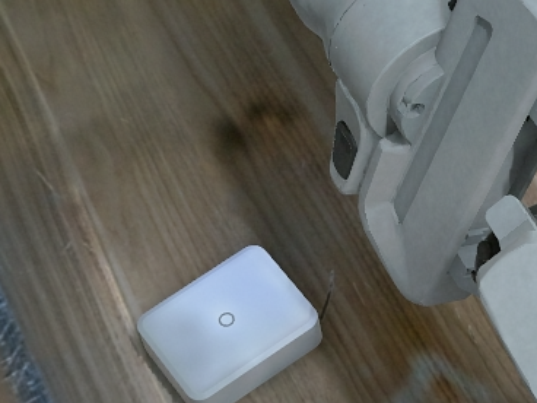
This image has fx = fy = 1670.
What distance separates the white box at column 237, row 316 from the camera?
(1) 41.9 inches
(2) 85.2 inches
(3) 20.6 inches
1
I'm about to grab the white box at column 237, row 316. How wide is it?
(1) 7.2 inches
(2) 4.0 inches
2
